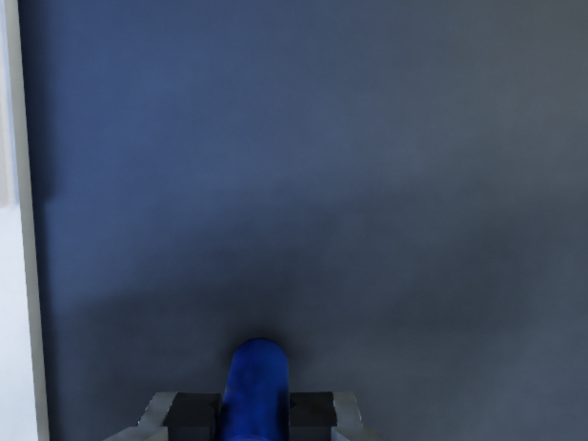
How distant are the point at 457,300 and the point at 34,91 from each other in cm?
12.9

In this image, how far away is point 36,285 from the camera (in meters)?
0.141

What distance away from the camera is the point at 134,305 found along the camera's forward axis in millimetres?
143

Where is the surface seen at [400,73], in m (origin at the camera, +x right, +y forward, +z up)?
(0.028, 0.134, 0.039)

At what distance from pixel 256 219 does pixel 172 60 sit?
0.157ft

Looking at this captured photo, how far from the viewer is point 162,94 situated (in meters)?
0.135

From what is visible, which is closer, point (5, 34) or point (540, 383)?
point (5, 34)

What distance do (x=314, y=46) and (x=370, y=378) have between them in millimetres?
94

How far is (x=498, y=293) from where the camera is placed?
143 millimetres

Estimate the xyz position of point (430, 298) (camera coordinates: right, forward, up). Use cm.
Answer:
(3.9, 14.3, -2.2)

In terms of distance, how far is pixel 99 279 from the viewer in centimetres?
14.2

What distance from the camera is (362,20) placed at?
0.132 m

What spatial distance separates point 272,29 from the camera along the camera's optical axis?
0.132 meters

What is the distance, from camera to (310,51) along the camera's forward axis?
0.437ft

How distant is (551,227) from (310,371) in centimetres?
7.9

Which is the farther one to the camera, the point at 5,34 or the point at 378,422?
the point at 378,422

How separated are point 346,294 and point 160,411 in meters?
0.061

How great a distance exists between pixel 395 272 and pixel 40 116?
10.6 cm

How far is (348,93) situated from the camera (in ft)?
0.442

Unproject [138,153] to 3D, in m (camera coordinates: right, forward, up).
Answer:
(-0.042, 0.137, 0.018)
